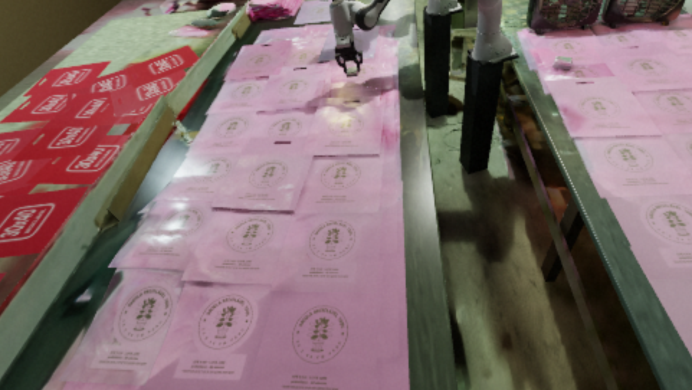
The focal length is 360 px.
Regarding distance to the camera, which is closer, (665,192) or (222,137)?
(665,192)

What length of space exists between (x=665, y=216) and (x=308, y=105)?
145.7cm

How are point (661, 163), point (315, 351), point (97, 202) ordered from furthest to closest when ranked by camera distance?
point (97, 202), point (661, 163), point (315, 351)

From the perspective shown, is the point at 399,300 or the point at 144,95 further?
the point at 144,95

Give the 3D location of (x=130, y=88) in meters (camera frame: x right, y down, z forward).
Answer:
(-1.233, -0.623, 2.175)

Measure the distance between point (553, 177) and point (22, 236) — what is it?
2663mm

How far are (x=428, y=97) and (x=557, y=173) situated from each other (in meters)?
1.084

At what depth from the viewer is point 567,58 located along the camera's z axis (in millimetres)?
1606

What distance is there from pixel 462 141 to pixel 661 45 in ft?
3.635

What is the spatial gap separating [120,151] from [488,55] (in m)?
1.711

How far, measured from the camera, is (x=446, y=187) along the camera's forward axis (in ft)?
7.592

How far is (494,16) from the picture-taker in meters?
1.587

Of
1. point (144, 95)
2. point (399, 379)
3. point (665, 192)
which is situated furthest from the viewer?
point (144, 95)

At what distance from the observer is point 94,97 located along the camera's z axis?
217.3 centimetres

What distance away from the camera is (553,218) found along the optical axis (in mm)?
1560

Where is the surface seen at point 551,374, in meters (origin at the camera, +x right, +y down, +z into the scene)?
(0.897, 0.777, 1.540)

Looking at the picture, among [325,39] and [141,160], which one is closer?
[141,160]

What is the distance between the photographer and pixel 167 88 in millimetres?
2105

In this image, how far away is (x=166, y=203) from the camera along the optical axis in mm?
1452

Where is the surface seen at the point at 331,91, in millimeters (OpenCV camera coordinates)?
(-67, -530, 1817)

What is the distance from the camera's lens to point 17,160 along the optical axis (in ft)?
6.096

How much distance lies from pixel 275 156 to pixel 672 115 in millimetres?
1609

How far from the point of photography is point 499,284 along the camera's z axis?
1.838 m
